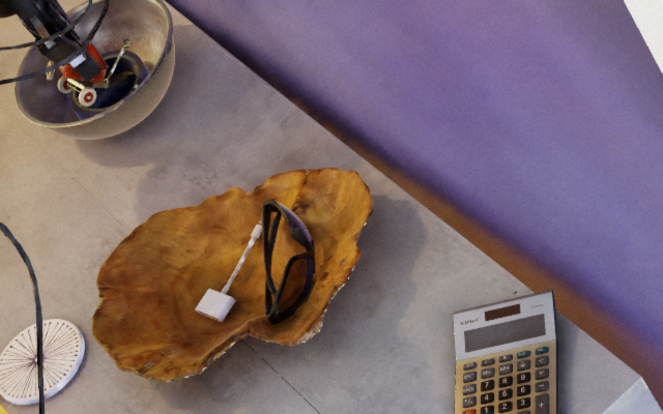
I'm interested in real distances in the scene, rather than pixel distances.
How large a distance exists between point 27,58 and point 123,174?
7.57 inches

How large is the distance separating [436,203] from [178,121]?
12.97 inches

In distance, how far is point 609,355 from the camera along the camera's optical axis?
84.59 inches

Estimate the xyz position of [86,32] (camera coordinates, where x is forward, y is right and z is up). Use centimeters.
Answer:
(271.6, -27.9, 19.9)

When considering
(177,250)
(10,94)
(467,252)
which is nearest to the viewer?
(467,252)

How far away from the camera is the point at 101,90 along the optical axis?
2711 mm

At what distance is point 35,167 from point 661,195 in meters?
1.060

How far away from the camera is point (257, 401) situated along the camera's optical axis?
230.4 cm

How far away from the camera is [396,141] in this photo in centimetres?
239.6

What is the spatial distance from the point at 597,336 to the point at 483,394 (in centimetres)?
21.6

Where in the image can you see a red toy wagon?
(89, 94)

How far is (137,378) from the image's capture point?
7.860 ft

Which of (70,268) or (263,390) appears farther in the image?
(70,268)

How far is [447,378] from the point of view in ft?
7.271

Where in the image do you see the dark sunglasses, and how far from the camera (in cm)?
(291, 279), 230.3 cm

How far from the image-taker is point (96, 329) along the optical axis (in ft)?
7.830

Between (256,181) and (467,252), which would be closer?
(467,252)

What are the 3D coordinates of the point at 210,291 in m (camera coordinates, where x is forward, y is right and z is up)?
(2.396, -0.121, -0.085)

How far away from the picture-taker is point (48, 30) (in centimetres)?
248.7

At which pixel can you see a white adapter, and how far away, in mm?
(219, 306), 2378 mm
